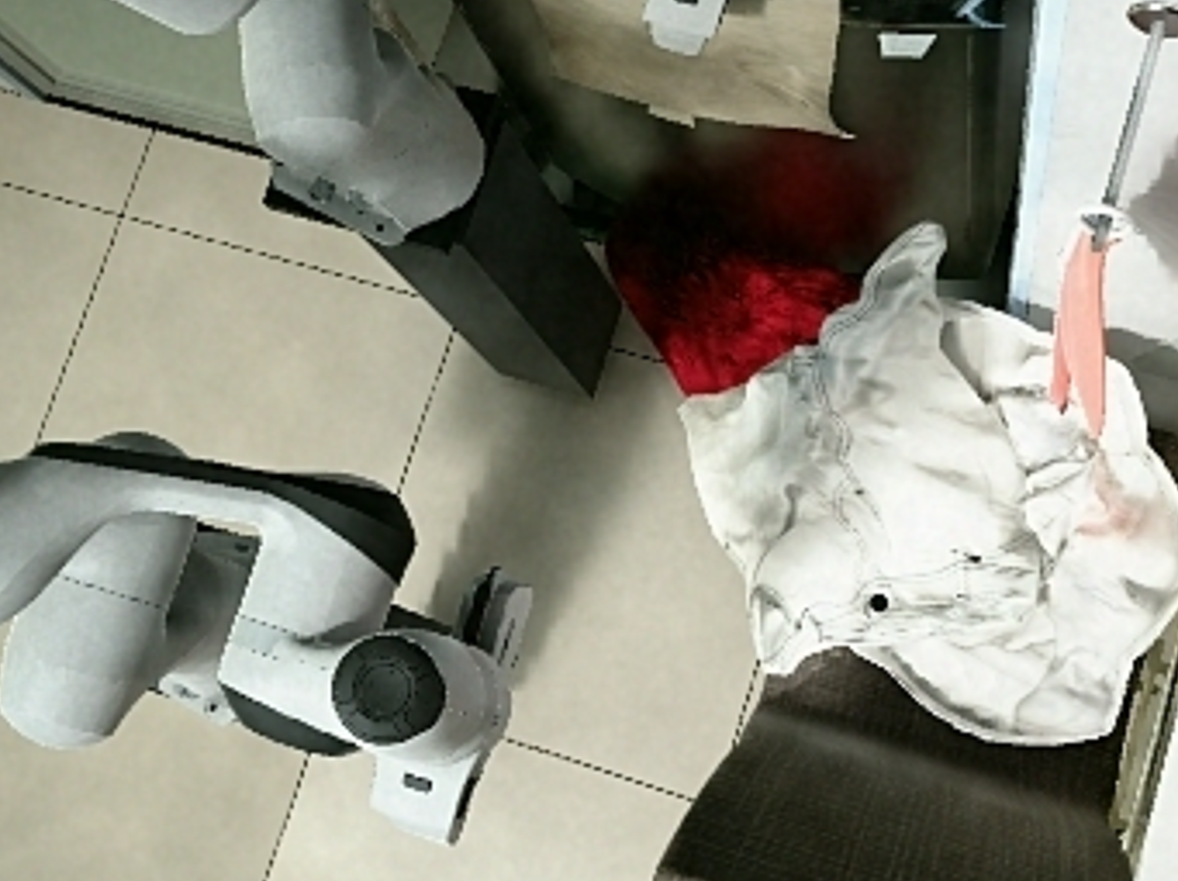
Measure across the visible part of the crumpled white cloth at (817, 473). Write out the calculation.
Physical span ≈ 30.5 cm
Edge pixels: (705, 512), (994, 414)
Span in the image = sqrt((994 - 705)^2 + (512 - 414)^2) = 305 px
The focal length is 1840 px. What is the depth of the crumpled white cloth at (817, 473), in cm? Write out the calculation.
Depth = focal length * physical span / span in the image = 1840 * 30.5 / 305 = 184.0 cm
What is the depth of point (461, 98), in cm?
186.9
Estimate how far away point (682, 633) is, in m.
2.44
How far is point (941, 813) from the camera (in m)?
1.64
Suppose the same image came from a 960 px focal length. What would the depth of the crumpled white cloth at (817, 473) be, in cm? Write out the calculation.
Depth = focal length * physical span / span in the image = 960 * 30.5 / 305 = 96.0 cm
